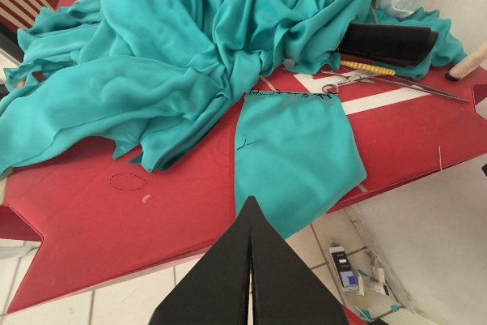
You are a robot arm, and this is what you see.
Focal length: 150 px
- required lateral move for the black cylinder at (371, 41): Right
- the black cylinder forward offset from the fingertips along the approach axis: 17.8 centimeters
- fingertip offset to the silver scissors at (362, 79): Right: 16.9 centimeters, up: 7.6 centimeters, forward: 17.7 centimeters
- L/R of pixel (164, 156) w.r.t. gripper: Left
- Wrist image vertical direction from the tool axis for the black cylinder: Up
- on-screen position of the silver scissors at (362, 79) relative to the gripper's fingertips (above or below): Above
